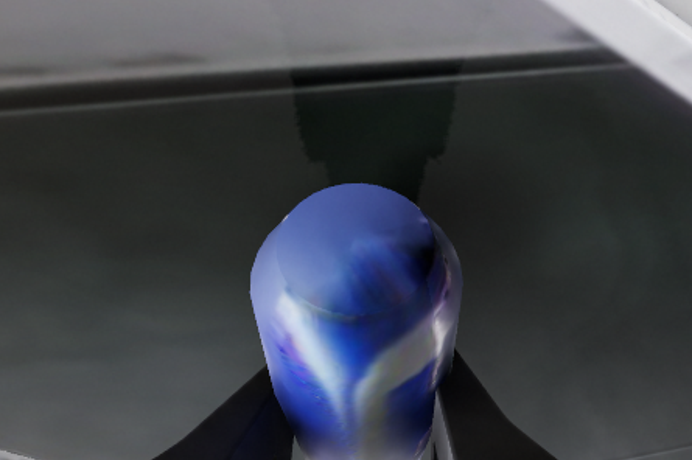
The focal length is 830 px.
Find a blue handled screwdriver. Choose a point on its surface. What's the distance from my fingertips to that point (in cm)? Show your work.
Where the fingertips would meet: pixel (361, 384), depth ≈ 13.1 cm
Blue handled screwdriver: pixel (384, 319), depth ≈ 9.0 cm
Forward = object depth − fingertip depth = 9.0 − 13.1 = -4.1 cm
Right of the fingertips ≈ 0.5 cm
Down from the fingertips ≈ -1.9 cm
Distance = √(forward² + right² + down²) = √((-4.1)² + 0.5² + (-1.9)²) = 4.5 cm
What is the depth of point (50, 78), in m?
0.122
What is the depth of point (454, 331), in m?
0.102
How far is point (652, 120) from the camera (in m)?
0.128
